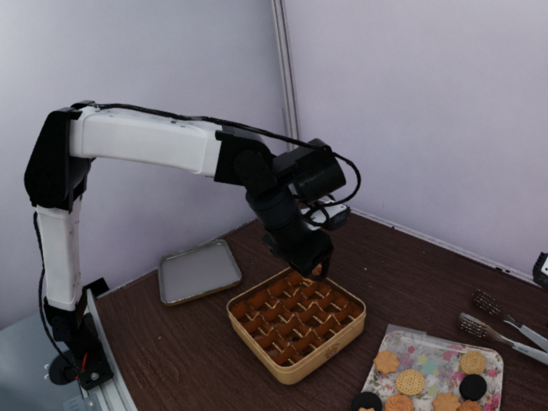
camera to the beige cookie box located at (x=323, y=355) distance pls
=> About 422 mm.
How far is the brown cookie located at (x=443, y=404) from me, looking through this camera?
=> Maybe 312 mm.
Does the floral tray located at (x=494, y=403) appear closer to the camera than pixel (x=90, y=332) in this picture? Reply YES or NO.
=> YES
